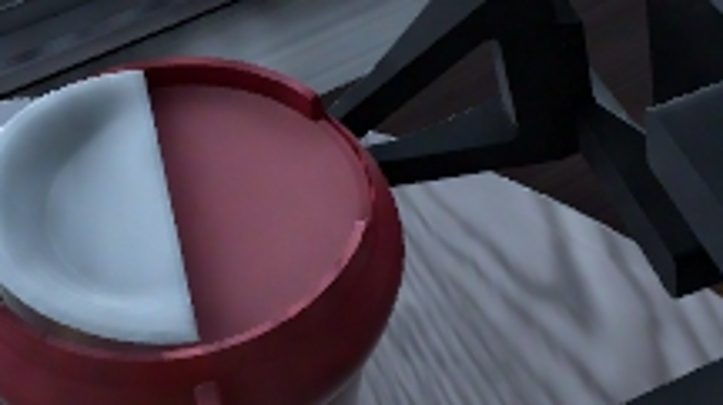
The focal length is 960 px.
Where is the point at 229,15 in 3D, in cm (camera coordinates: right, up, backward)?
(-8.5, 12.0, -60.1)

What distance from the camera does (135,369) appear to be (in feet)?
0.482

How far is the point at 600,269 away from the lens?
33.9cm

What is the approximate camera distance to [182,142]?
18.7 centimetres

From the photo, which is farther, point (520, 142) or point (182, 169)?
point (520, 142)

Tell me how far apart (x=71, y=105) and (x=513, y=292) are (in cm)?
19.0

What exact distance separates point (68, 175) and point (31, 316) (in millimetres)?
35

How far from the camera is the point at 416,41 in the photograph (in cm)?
22.2

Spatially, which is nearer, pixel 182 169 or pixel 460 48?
pixel 182 169

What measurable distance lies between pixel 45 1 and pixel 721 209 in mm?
452

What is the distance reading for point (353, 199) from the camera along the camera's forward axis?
0.584ft

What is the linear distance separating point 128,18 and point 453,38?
15.64 inches

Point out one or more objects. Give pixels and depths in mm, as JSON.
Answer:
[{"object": "red cup", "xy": [232, 269], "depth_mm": 166}]

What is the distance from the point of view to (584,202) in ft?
2.785

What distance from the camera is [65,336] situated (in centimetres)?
15.0

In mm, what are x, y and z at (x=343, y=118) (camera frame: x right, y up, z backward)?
(-5, 20, -227)

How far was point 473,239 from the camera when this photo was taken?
34.7 cm
